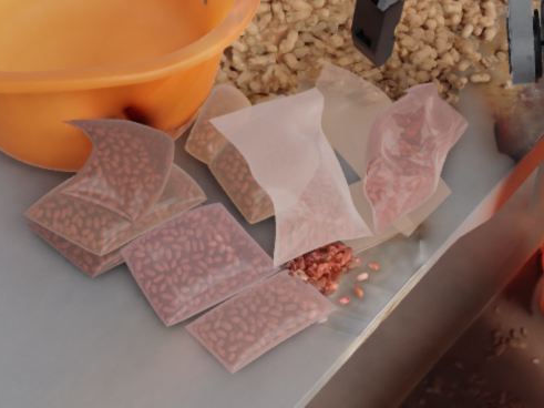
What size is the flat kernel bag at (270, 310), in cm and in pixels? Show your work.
Actual size ≈ 15.2 cm
Endpoints: (208, 350), (312, 285)
Size in pixels = √((312 - 208)² + (350 - 285)²) = 123 px
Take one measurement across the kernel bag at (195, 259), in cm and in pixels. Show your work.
Actual size ≈ 15.1 cm
Endpoints: (141, 289), (247, 232)
Size in pixels = √((247 - 141)² + (289 - 232)²) = 120 px
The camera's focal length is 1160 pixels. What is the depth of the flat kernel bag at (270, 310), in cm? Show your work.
Depth = focal length × actual size / size in pixels = 1160 × 15.2 / 123 = 143.3 cm
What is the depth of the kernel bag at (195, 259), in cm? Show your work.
Depth = focal length × actual size / size in pixels = 1160 × 15.1 / 120 = 146.0 cm
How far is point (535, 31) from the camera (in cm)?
104.4
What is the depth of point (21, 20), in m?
1.78
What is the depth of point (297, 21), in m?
1.71
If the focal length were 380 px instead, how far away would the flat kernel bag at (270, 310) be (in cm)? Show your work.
Depth = focal length × actual size / size in pixels = 380 × 15.2 / 123 = 47.0 cm
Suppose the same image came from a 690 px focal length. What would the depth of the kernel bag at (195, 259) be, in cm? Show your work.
Depth = focal length × actual size / size in pixels = 690 × 15.1 / 120 = 86.8 cm
